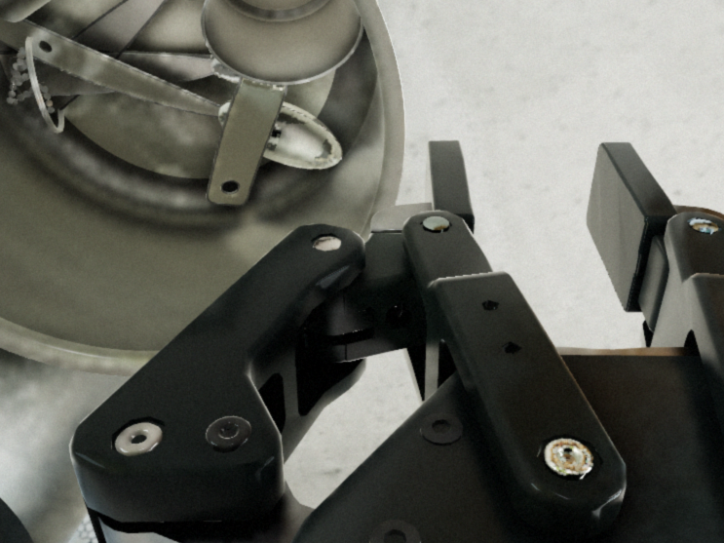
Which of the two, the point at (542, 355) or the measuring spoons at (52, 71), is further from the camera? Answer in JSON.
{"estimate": "measuring spoons at (52, 71)"}

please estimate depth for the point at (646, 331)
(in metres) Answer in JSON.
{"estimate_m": 0.134}

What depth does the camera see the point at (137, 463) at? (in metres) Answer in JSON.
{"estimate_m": 0.080}

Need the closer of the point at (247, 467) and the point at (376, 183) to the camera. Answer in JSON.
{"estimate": "point at (247, 467)"}

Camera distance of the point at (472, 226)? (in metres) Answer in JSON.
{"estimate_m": 0.132}

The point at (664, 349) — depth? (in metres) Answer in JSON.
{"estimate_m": 0.100}

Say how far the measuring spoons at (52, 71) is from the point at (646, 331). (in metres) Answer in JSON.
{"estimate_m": 0.252}

